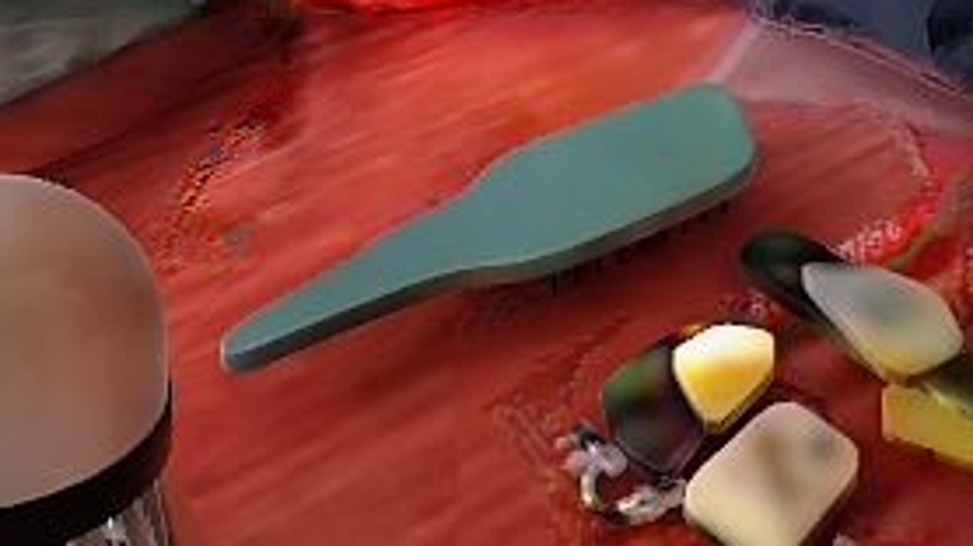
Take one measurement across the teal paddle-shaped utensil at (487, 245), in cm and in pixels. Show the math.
Real size ≈ 13.2 cm
Opposite edges: (227, 368), (748, 122)
Size in the image = sqrt((748 - 227)^2 + (368 - 122)^2) = 576 px
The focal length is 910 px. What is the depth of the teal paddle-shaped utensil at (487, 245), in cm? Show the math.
Depth = focal length * real size / size in the image = 910 * 13.2 / 576 = 20.9 cm
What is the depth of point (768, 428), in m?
0.163
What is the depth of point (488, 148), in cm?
26.8
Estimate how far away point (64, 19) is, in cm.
27.4
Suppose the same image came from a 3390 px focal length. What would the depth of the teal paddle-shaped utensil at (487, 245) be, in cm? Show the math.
Depth = focal length * real size / size in the image = 3390 * 13.2 / 576 = 77.7 cm
